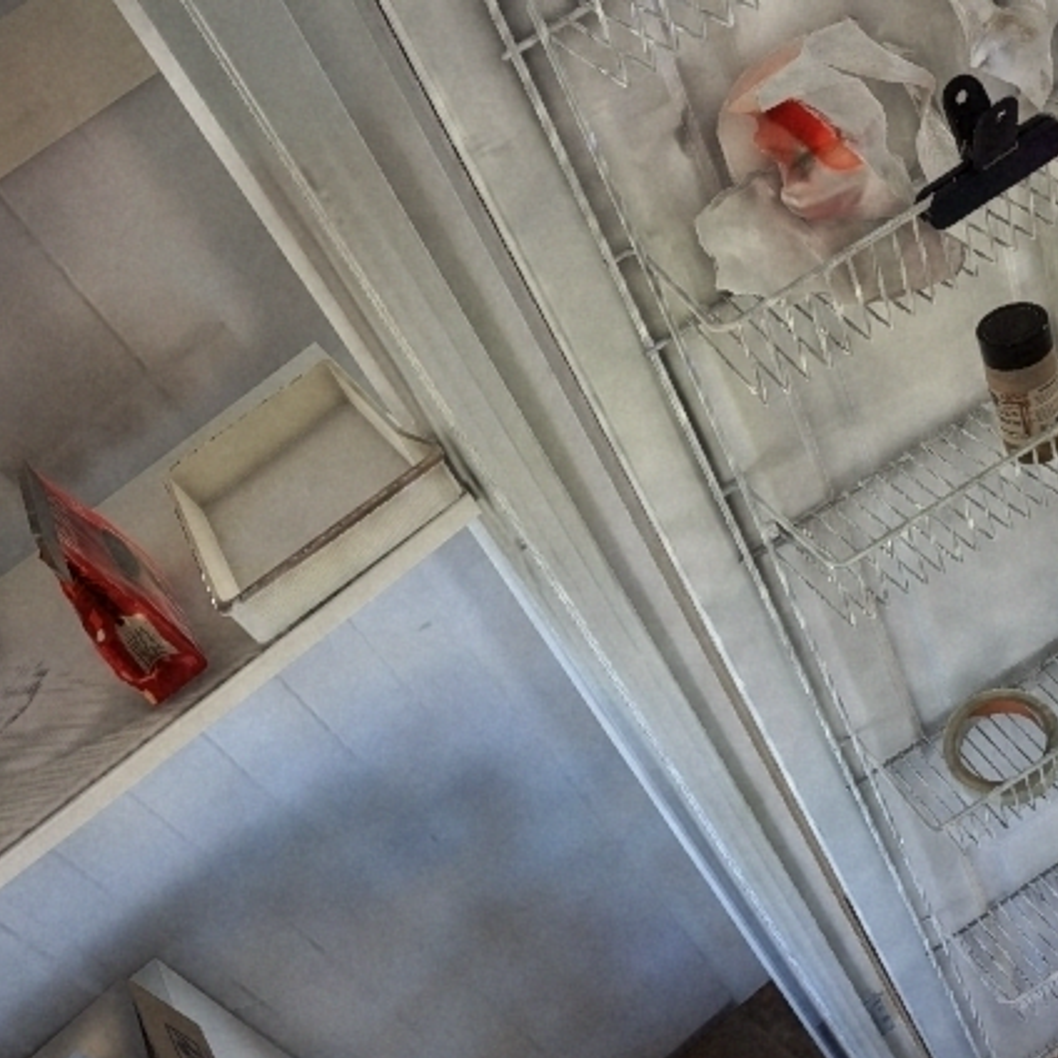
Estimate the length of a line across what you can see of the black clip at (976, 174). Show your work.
Physical size ≈ 6.8 cm
Opposite edges: (950, 226), (1015, 97)
Size in the image = sqrt((1015 - 950)^2 + (226 - 97)^2) = 144 px
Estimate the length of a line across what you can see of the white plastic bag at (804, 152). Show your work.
Physical size ≈ 14.6 cm
Opposite edges: (694, 221), (930, 74)
Size in the image = sqrt((930 - 694)^2 + (221 - 74)^2) = 278 px
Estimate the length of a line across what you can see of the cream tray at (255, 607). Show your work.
Physical size ≈ 15.7 cm
Opposite edges: (199, 568), (395, 421)
Size in the image = sqrt((395 - 199)^2 + (568 - 421)^2) = 245 px
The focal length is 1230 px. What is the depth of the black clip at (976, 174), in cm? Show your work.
Depth = focal length * physical size / size in the image = 1230 * 6.8 / 144 = 58.1 cm
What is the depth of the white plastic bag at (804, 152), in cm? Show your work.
Depth = focal length * physical size / size in the image = 1230 * 14.6 / 278 = 64.6 cm
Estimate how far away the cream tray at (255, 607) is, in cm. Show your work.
Depth = focal length * physical size / size in the image = 1230 * 15.7 / 245 = 78.8 cm
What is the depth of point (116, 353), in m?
0.94
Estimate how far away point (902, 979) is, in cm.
128.6
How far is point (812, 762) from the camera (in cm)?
102.7
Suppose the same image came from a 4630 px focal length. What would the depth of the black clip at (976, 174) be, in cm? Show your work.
Depth = focal length * physical size / size in the image = 4630 * 6.8 / 144 = 218.6 cm
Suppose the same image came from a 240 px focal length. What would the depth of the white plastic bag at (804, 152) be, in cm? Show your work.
Depth = focal length * physical size / size in the image = 240 * 14.6 / 278 = 12.6 cm
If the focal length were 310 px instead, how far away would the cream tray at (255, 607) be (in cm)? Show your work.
Depth = focal length * physical size / size in the image = 310 * 15.7 / 245 = 19.9 cm
